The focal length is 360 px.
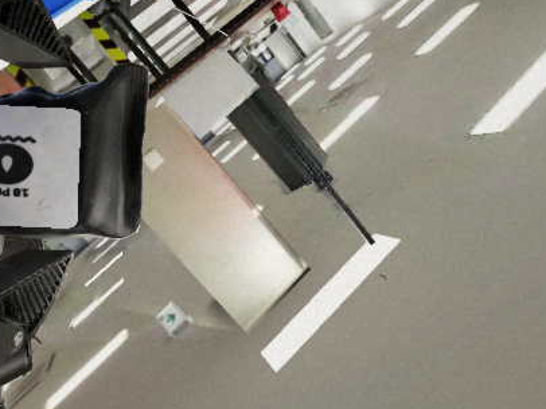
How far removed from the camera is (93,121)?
14.1 centimetres

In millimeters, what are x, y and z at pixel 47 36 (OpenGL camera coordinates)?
(-96, 71, -125)

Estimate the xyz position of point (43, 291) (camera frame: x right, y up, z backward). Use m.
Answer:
(-0.096, -0.035, -0.134)

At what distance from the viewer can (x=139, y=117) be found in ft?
0.52

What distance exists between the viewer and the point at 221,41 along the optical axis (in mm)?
1392

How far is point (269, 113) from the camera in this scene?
2.05m

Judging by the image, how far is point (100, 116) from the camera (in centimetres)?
14.3

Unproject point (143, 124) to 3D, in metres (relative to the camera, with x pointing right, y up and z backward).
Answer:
(-0.065, 0.040, -0.160)

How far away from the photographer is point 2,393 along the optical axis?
481mm

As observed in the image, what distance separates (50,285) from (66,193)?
4.1cm

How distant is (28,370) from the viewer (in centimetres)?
51.0

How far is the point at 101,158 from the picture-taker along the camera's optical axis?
147 millimetres

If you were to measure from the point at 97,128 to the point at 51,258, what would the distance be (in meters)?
0.06

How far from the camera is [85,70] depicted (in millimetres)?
1171
